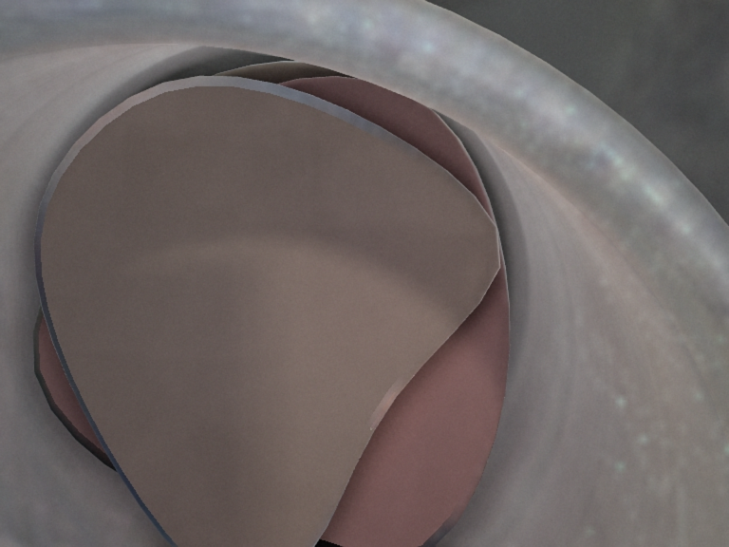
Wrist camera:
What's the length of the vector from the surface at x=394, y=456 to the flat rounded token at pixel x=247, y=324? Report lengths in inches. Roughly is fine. 1 inch
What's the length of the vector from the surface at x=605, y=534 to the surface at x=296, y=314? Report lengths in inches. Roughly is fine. 2 inches
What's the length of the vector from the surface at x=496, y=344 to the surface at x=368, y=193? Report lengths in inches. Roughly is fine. 1 inch
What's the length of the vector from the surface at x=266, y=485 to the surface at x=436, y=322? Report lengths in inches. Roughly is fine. 1 inch
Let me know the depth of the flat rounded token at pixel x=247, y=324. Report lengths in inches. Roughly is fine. 4 inches
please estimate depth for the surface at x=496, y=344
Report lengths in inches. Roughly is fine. 4 inches
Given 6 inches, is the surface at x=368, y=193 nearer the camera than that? Yes
